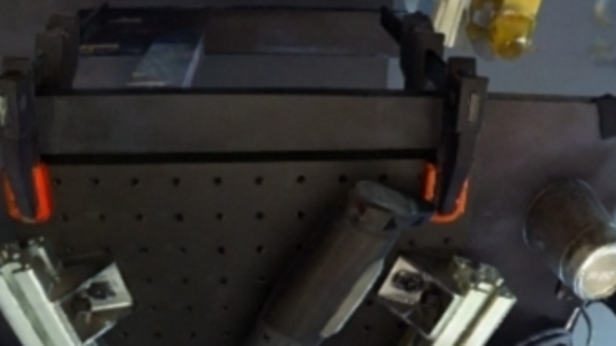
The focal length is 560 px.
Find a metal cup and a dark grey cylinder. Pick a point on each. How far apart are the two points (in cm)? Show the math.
Metal cup: pixel (548, 223), depth ~ 36.3 cm
Dark grey cylinder: pixel (281, 325), depth ~ 34.6 cm
Gap across the image ~ 19.2 cm
Depth gap = 36.3 - 34.6 = 1.7 cm
Distance = sqrt(gap across the image**2 + depth gap**2) = sqrt(19.2**2 + 1.7**2) = 19.3 cm
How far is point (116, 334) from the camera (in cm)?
37.8
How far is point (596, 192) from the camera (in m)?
0.394
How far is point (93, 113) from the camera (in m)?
0.321
